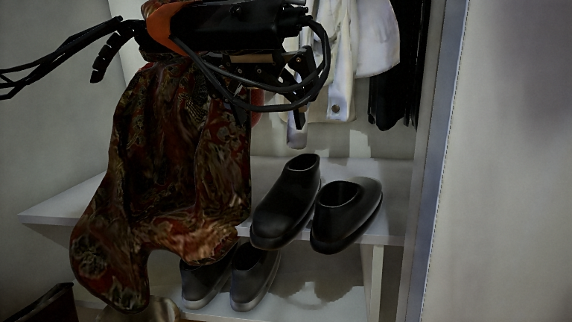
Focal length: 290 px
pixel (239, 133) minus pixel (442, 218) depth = 303 mm.
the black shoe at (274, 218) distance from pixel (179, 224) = 178 mm.
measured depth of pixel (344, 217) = 414 mm.
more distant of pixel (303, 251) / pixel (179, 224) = Pixel (303, 251).
